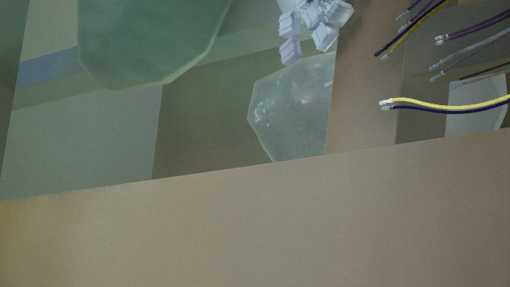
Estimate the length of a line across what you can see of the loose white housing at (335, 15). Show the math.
Actual span: about 1.1 cm
Edge pixels: (330, 23), (345, 3)
Span in the image = sqrt((345 - 330)^2 + (23 - 3)^2) = 25 px
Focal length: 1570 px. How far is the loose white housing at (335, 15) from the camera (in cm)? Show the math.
Distance = focal length * actual span / span in the image = 1570 * 1.1 / 25 = 69.1 cm
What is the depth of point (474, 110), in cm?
59.2
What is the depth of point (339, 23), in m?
0.669
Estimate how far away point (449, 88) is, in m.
0.606
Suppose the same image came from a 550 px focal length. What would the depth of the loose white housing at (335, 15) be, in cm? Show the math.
Distance = focal length * actual span / span in the image = 550 * 1.1 / 25 = 24.2 cm
